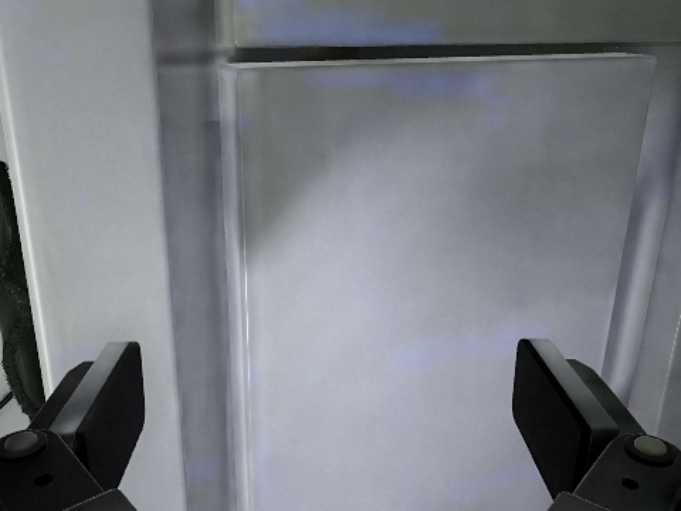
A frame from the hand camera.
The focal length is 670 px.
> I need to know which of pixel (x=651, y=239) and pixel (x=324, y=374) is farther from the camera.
Pixel (x=651, y=239)
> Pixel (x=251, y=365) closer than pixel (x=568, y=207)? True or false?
True
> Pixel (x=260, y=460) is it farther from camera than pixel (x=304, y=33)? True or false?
True
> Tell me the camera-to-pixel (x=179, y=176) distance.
Roughly 199 mm
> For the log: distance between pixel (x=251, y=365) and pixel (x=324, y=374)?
Roughly 26 mm
